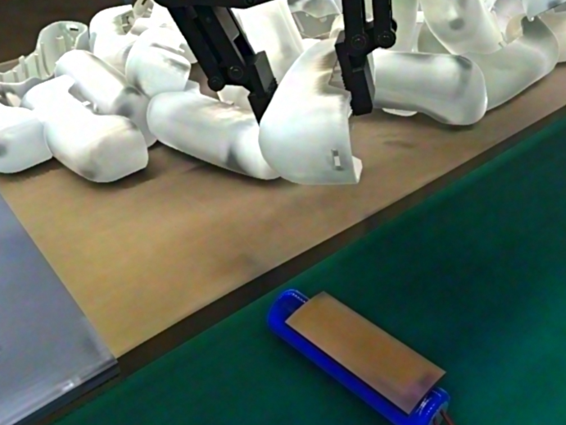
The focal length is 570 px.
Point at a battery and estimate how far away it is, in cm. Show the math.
Location: (396, 371)
Opposite edges: (372, 407), (418, 354)
Size in pixels = √((418 - 372)² + (407 - 354)²) = 70 px
True size ≈ 2.3 cm
Distance = focal length × true size / size in pixels = 570 × 2.3 / 70 = 18.7 cm
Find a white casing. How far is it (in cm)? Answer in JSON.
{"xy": [306, 112], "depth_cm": 18.9}
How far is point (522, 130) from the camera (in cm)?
32.6
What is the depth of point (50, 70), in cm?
40.4
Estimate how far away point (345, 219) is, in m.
0.266
